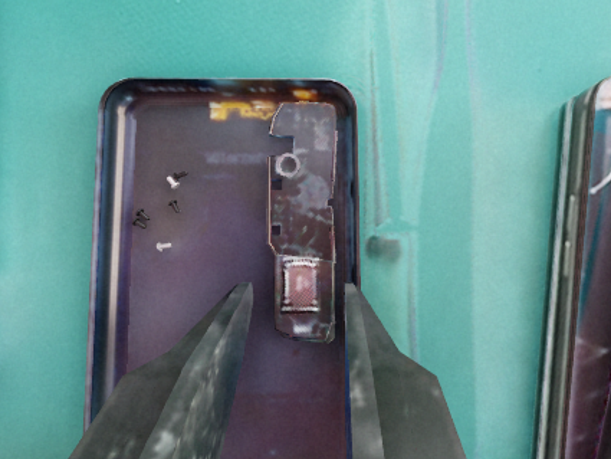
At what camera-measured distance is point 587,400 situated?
7.7 centimetres

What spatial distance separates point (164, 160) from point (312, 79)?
0.053 metres

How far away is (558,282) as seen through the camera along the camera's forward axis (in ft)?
0.274

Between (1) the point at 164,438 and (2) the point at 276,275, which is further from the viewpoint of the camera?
(2) the point at 276,275

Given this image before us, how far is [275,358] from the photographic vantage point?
0.093 m

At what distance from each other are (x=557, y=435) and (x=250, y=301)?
9.0 centimetres

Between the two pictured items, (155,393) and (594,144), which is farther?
(594,144)

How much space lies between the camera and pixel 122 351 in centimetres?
9.6

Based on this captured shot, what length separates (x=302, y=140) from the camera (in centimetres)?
9.3

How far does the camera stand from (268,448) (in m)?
0.093

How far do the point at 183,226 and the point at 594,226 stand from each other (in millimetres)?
119

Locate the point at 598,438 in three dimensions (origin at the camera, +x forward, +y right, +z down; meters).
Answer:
(0.076, 0.077, 0.055)

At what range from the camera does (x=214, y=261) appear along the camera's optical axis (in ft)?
0.313

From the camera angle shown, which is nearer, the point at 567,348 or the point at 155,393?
the point at 155,393

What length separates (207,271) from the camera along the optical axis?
0.095 meters

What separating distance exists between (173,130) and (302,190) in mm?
46

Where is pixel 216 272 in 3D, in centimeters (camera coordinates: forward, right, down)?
(9.5, -2.7, 1.3)
